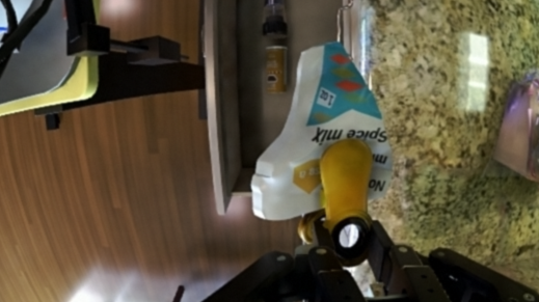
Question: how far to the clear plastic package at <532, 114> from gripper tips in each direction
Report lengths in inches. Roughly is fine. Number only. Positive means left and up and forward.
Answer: [-10, 4, 4]

